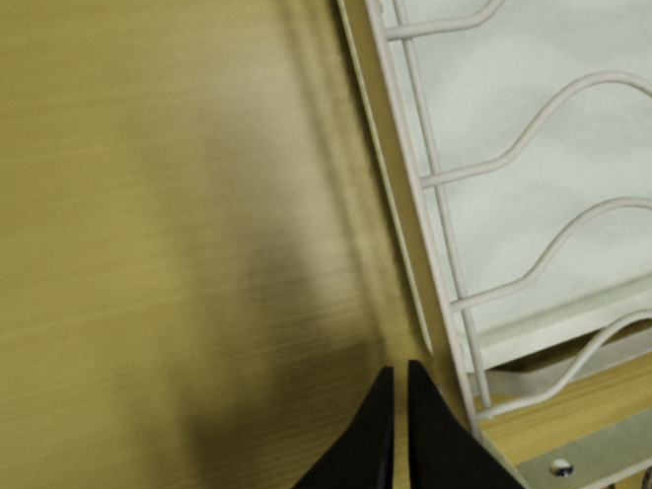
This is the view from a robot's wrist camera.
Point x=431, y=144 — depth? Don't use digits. one hundred eight millimetres
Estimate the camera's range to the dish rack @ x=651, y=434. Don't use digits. one hundred millimetres
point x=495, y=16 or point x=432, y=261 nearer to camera point x=432, y=261
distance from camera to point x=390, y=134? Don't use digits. eighty-five millimetres
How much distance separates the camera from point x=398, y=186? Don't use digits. ninety-one millimetres
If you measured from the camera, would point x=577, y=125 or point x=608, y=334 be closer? point x=608, y=334
